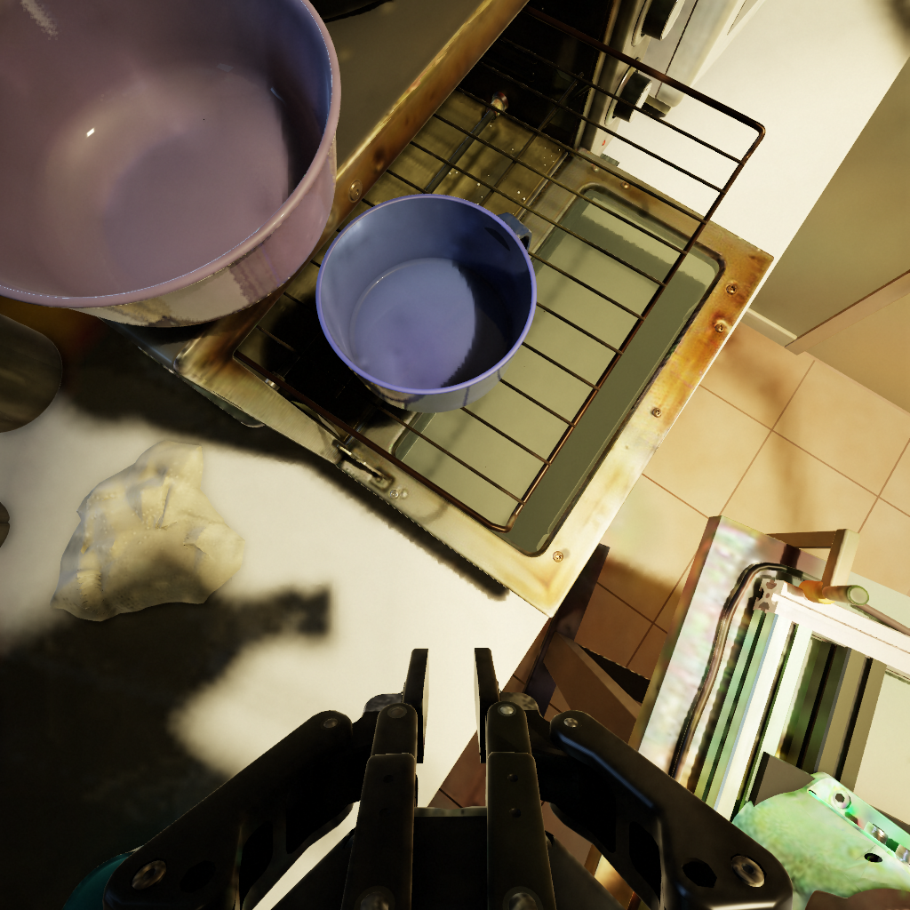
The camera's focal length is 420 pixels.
> Where along the depth axis is the blue mug located at 401,309, counting from the camera (millimetres)? Leave out the unit.
254
> In image space from the wrist cam, does the gripper go up or down toward the blue mug located at 401,309?
up
> What's the remaining forward stroke to the spot at 266,631 (millimetres)? Leave out the unit.
188
> Need to know: does aligning with the spot at 851,866 require a leftward move of the jaws? (Y/N)
N
> How far is the fingertip position from the spot at 163,685 (millimetres)? Leave out the unit.
327
> Tell me the up/down offset of the spot at 851,866 relative to the end effector's line of sight in the wrist image. [millimetres]
254 down
